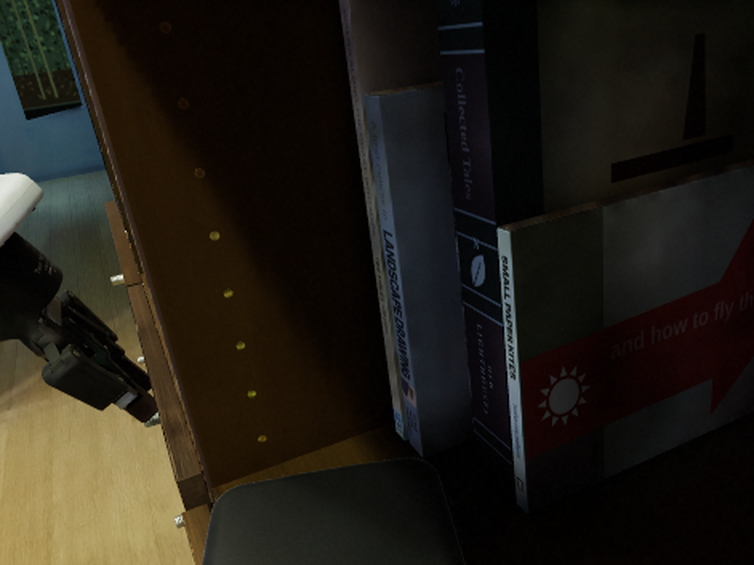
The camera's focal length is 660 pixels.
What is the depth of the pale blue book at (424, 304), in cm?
37.0
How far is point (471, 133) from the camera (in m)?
0.29
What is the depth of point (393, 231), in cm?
33.6
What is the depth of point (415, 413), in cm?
38.3
